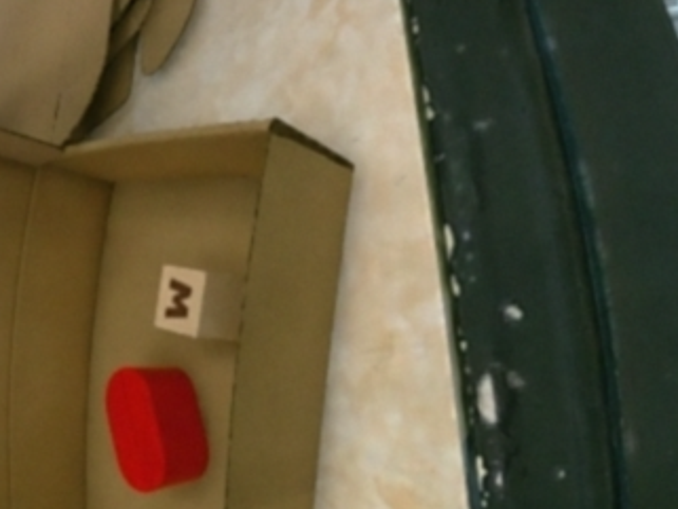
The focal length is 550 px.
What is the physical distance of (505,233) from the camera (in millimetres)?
208

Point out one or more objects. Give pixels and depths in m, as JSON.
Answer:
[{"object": "wooden letter cube", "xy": [201, 300], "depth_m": 0.240}, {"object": "red oval block", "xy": [140, 400], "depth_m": 0.250}]

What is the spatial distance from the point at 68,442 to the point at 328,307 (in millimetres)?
211

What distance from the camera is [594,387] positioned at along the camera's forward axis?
180 mm

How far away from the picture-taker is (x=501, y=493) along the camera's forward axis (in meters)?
0.192

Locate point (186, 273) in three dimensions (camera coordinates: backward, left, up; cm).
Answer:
(-24.7, 7.0, -0.8)

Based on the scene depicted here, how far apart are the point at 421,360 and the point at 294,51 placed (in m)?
0.174

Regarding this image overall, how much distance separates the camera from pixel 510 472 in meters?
0.192

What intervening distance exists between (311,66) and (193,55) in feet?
0.319

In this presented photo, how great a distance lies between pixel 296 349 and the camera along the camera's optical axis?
8.66 inches

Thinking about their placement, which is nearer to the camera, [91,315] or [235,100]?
[235,100]

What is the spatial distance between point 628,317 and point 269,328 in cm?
13.2

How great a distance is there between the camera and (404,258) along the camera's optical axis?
231 millimetres

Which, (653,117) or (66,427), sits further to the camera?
(66,427)

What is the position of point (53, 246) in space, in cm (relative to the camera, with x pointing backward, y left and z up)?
(-30.5, 17.3, 0.8)

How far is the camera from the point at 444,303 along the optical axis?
0.221 m

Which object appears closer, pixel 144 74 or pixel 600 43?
pixel 600 43

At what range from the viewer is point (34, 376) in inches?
11.57
